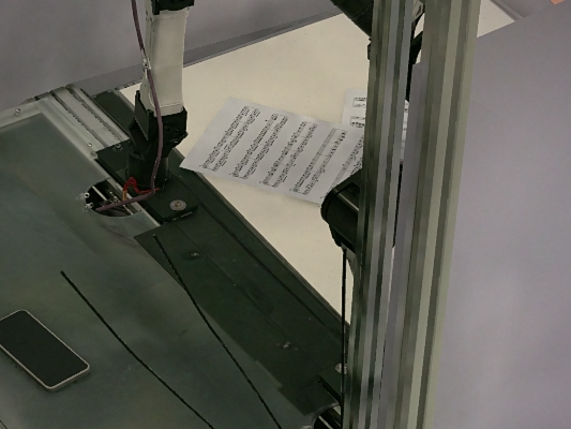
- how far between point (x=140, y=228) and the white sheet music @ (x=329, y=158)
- 0.35 metres.
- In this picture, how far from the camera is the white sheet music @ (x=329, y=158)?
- 3.64 metres.
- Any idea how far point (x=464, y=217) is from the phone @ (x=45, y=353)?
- 0.94 metres.
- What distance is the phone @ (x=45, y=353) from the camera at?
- 3.24 metres.
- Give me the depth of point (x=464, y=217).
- 2.49 metres.
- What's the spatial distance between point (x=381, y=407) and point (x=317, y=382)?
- 0.64 metres.
